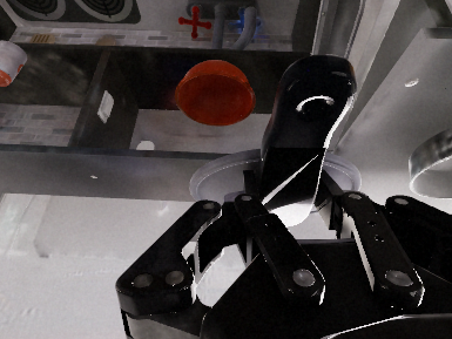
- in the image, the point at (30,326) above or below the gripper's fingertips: below
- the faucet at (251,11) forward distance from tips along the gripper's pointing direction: 30.0 cm
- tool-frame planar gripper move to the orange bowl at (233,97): 2.9 cm left and 2.8 cm up
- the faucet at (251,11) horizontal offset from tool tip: 0.1 cm left
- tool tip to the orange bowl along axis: 25.4 cm
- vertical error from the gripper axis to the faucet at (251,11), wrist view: 15.0 cm up
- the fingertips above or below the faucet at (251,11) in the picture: below
